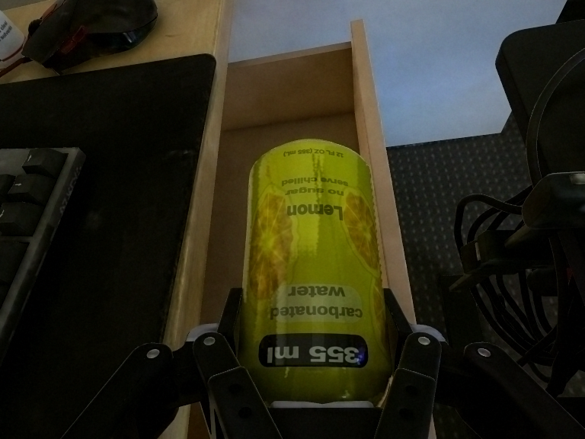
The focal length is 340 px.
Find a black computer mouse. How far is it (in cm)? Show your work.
Location: (119, 25)
Edges: (25, 37), (146, 37)
Apparent span = 146 − 25 = 121 px
True span ≈ 10.3 cm
Distance = focal length × true span / apparent span = 340 × 10.3 / 121 = 28.9 cm
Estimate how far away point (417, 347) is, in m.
0.121
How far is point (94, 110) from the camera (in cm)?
26.4
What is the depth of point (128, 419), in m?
0.098
